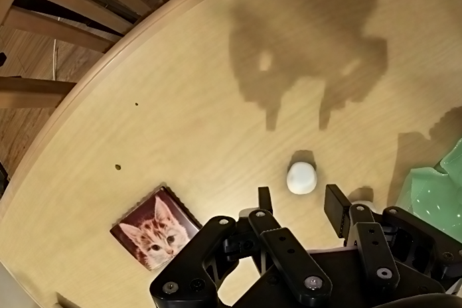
the marshmallow near (306, 176) measured width: 1.1 inches.
distance from camera to the cat picture block: 9.7 inches.
